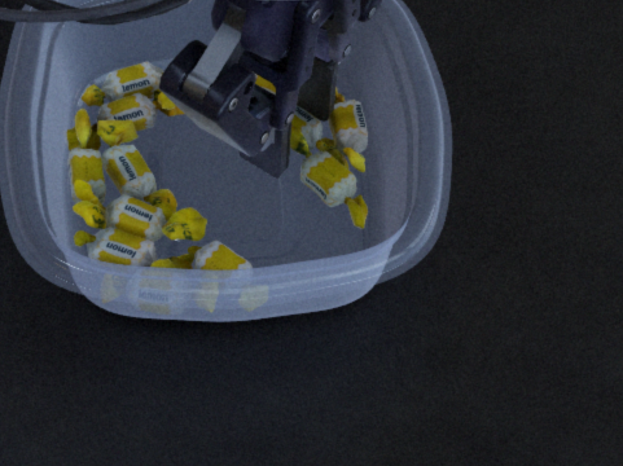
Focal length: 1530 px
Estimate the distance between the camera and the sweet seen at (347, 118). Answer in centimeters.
65.5
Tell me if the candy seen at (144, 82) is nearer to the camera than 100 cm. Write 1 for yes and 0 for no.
1
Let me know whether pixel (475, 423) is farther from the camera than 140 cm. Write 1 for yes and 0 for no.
0
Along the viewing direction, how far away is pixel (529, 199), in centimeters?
65.3
